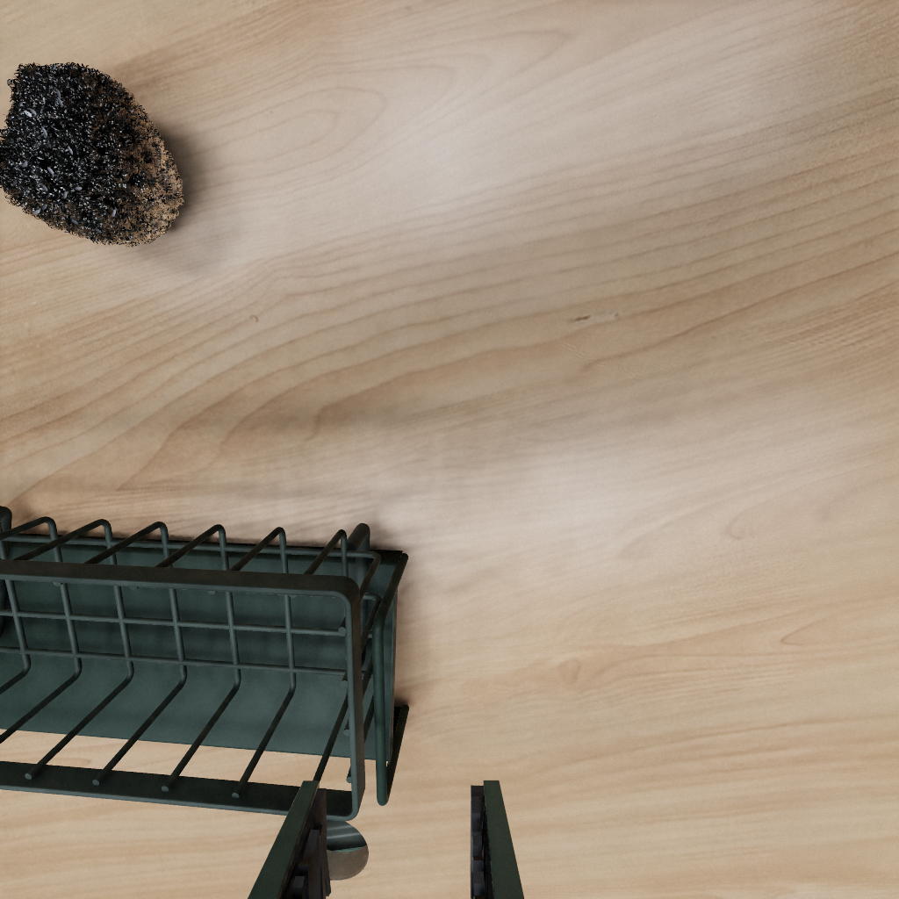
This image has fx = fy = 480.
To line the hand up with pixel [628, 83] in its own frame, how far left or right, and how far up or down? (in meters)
0.083 m to the right, then 0.234 m up

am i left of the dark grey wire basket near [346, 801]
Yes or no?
no

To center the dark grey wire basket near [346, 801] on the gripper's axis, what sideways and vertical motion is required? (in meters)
0.025 m to the left, then 0.034 m down

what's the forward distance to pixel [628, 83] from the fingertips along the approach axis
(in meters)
0.088 m

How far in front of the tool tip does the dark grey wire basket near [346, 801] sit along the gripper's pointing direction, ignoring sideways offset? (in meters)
0.048 m

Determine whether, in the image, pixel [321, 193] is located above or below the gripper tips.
above

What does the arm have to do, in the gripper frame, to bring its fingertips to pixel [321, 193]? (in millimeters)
43 mm to the left, then 199 mm up, then 104 mm forward

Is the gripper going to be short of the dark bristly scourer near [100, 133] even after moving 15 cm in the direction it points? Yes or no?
no

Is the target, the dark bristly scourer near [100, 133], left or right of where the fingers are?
left

